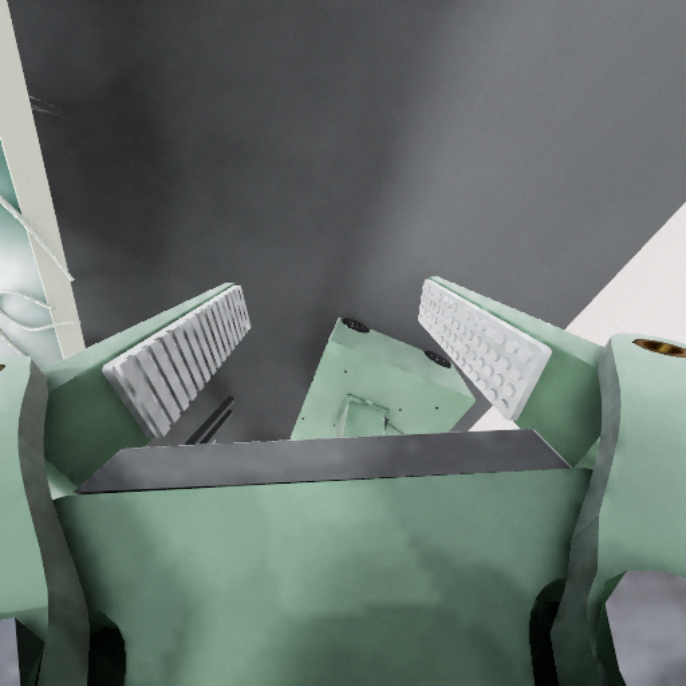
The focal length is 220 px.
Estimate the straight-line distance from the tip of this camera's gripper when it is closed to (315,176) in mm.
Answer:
936

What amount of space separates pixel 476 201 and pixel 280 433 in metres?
1.59

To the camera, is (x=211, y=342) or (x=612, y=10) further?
(x=612, y=10)

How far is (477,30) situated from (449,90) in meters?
0.13

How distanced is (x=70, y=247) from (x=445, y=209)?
5.792 feet

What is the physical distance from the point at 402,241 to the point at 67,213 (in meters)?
1.54

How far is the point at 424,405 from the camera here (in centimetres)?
81.1

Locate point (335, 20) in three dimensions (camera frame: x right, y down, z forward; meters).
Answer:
(-0.022, -0.974, 0.653)

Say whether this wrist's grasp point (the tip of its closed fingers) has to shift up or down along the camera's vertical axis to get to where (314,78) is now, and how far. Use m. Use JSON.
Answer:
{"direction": "up", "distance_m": 0.845}

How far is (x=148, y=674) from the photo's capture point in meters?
0.01

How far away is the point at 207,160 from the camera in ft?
2.78

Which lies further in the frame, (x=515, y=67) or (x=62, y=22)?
(x=62, y=22)

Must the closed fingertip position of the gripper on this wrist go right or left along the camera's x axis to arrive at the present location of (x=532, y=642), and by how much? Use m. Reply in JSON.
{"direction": "right", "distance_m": 0.019}

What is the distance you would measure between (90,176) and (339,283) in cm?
115.7

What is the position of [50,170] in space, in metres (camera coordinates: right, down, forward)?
(-1.270, -0.747, 0.937)

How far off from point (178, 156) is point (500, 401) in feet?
4.25

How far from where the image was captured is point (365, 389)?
814mm

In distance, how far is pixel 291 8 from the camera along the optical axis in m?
0.65

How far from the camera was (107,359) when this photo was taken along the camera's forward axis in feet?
0.15

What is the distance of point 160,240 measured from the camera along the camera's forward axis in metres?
1.00

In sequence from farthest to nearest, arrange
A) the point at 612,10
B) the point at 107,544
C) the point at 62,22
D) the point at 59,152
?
the point at 59,152, the point at 62,22, the point at 612,10, the point at 107,544

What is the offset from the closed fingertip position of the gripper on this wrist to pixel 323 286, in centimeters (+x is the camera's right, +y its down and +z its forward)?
(-8.5, -23.6, 87.6)

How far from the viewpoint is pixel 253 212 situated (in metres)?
0.90

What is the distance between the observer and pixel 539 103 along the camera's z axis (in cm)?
67.1

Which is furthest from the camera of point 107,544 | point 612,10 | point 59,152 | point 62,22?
point 59,152

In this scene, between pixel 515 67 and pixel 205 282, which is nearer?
pixel 515 67

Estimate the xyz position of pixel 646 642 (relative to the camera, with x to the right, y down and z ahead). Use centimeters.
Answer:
(1.4, 1.4, 1.0)
